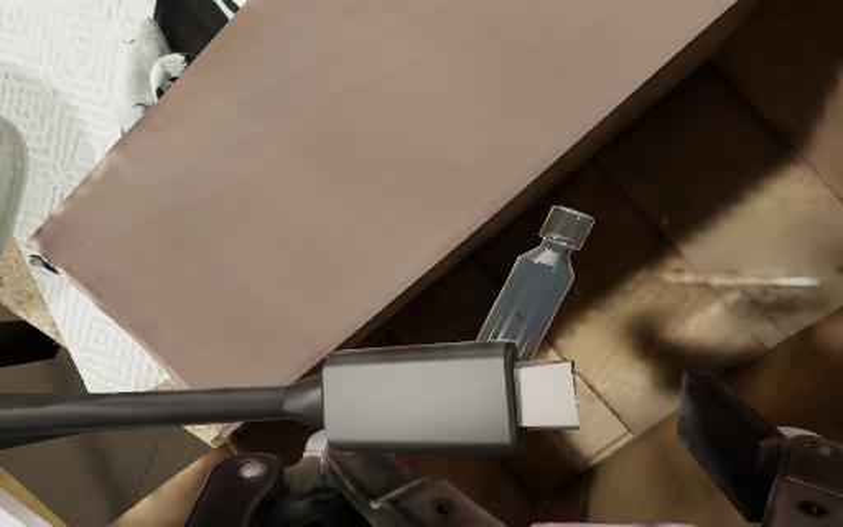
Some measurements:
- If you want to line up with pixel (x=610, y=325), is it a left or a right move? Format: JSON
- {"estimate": "right"}
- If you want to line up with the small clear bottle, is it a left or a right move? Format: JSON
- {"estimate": "right"}
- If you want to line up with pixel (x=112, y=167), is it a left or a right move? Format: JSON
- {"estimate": "left"}
